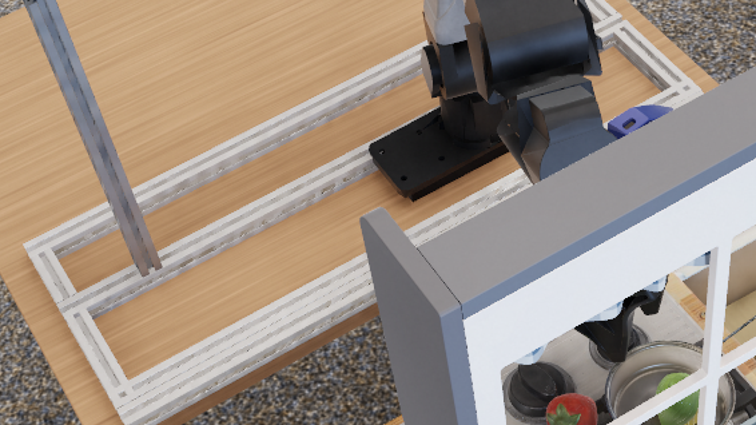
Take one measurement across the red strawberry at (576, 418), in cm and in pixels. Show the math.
Actual size ≈ 3.9 cm
Endpoints: (546, 418), (597, 418)
Size in the image = 597 - 546 = 51 px
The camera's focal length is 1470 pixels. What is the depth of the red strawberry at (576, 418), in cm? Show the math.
Depth = focal length · actual size / size in the image = 1470 · 3.9 / 51 = 112.4 cm
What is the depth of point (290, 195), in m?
1.328
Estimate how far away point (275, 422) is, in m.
1.829
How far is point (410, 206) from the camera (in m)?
1.331
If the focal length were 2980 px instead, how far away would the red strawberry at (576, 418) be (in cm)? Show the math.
Depth = focal length · actual size / size in the image = 2980 · 3.9 / 51 = 227.9 cm
